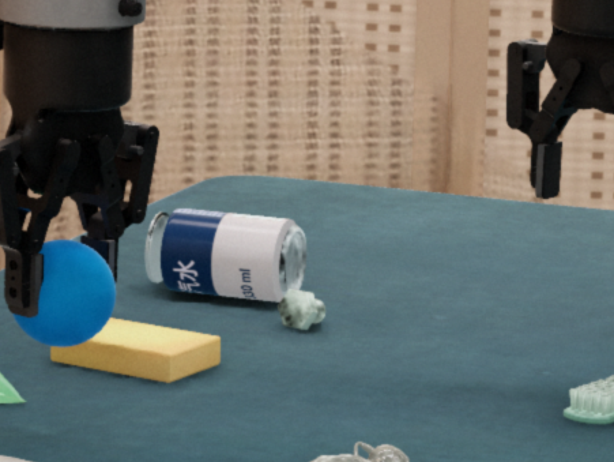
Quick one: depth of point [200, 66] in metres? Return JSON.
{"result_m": 2.9}
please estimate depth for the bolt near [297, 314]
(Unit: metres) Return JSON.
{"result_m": 2.3}
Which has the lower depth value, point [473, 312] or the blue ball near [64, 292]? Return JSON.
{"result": "blue ball near [64, 292]"}
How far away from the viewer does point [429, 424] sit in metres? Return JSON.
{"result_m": 2.0}
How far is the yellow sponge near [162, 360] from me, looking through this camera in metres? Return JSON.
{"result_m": 2.1}
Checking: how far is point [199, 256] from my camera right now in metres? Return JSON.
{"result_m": 2.3}
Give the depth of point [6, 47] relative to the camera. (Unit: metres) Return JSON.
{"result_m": 1.8}
